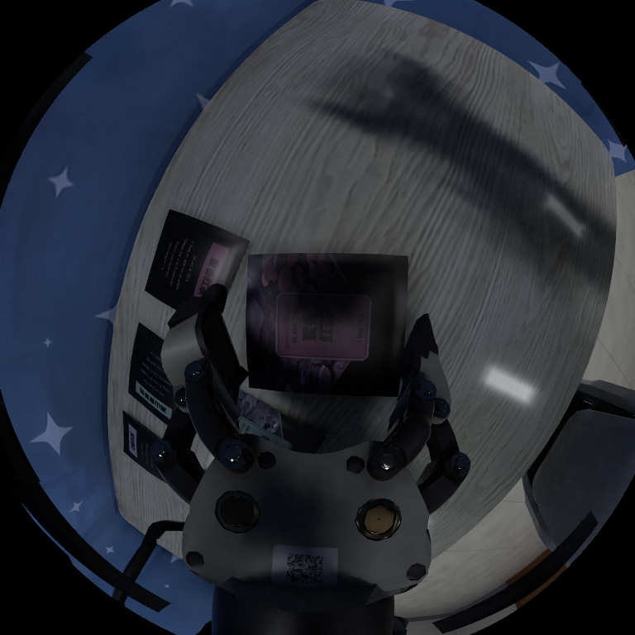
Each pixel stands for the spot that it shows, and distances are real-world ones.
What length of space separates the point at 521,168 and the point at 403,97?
129 millimetres

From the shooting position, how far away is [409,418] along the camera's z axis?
0.070 metres

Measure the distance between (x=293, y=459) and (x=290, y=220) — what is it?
0.158m

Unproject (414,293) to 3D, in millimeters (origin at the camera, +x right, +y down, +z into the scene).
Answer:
(71, -17, 168)

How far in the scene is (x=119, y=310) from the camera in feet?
0.648

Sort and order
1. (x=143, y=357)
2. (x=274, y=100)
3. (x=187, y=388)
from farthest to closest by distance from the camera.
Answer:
1. (x=143, y=357)
2. (x=274, y=100)
3. (x=187, y=388)

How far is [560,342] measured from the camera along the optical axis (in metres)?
0.156

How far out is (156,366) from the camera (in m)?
0.192

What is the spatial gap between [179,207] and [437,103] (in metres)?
0.256

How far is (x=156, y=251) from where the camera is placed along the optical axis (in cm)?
18.3

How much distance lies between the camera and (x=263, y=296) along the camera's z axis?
0.132 meters

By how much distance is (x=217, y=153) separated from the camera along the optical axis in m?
0.170

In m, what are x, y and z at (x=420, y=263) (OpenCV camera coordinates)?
(0.076, -0.040, 0.165)

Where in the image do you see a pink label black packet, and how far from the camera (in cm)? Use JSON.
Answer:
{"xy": [298, 317], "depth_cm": 13.0}

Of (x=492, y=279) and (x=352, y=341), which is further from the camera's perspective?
(x=492, y=279)

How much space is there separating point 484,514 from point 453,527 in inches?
1.72

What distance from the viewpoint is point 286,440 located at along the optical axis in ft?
0.609

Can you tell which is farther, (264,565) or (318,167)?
(318,167)
